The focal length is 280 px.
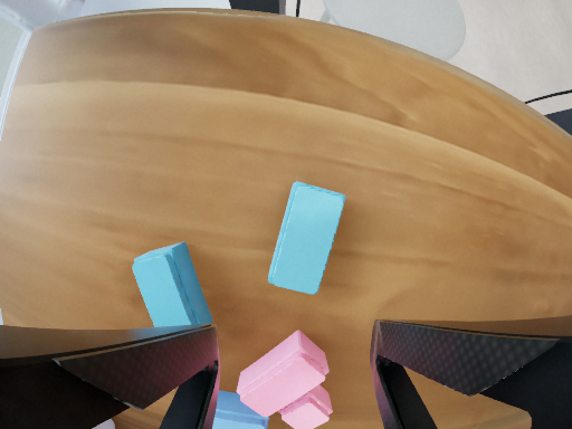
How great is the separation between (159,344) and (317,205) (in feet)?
0.240

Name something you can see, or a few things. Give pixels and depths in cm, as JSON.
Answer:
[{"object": "pink toy block", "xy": [261, 382], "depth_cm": 10.4}, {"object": "turquoise toy block", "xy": [294, 248], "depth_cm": 9.8}]

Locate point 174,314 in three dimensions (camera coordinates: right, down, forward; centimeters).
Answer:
(-4.4, 4.0, 10.0)

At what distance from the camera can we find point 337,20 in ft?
1.271

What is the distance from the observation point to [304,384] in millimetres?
104

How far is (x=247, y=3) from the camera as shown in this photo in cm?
18.3

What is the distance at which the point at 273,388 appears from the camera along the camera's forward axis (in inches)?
4.09

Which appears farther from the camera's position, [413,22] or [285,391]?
[413,22]

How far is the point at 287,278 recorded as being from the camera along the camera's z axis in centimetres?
9.9

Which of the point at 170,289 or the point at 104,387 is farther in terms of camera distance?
the point at 170,289

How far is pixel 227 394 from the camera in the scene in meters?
0.123

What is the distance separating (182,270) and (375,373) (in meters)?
0.081

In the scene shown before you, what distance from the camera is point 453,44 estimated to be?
38.4 centimetres

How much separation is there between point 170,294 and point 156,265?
0.041 feet

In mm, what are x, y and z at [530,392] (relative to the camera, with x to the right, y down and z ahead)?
(28, 20, 18)

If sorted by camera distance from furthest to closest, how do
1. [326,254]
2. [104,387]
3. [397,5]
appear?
1. [397,5]
2. [326,254]
3. [104,387]

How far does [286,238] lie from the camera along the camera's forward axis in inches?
3.86

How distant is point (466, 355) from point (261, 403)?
106 mm
